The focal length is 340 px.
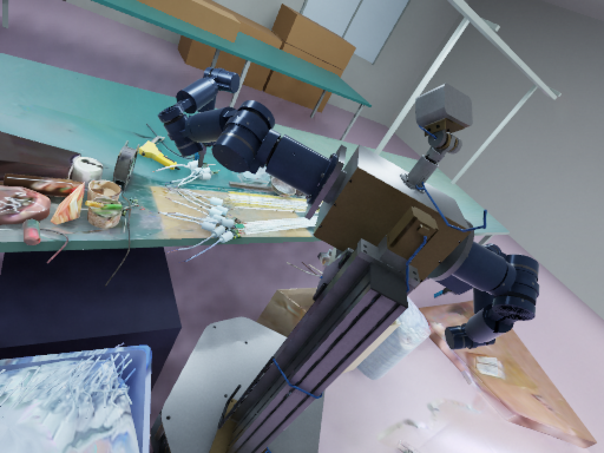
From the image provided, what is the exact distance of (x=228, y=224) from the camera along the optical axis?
1181 mm

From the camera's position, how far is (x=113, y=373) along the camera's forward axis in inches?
37.00

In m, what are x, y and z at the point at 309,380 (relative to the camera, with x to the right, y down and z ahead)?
(0.017, 0.348, 0.766)

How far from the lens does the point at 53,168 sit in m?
0.96

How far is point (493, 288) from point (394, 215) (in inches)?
13.37

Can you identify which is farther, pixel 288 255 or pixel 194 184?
pixel 288 255

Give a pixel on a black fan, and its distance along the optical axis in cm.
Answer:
(127, 161), 108.0 cm

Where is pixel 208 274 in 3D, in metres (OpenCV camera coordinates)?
(-0.570, 0.290, 2.058)

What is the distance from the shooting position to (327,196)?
2.632 ft

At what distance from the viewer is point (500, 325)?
93.2cm

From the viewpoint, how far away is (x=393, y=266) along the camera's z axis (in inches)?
26.63

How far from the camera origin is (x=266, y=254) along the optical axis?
2460 millimetres

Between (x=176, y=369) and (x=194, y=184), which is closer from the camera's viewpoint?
(x=194, y=184)

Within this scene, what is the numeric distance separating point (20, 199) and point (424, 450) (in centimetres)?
211.8

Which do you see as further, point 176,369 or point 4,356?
point 176,369

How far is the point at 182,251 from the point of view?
2.10 meters

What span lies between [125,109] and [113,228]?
797 mm

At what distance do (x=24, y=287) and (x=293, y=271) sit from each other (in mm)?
1626
